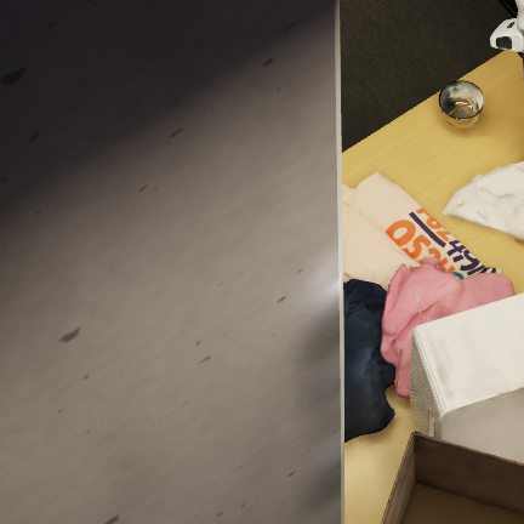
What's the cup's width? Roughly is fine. roughly 8 cm
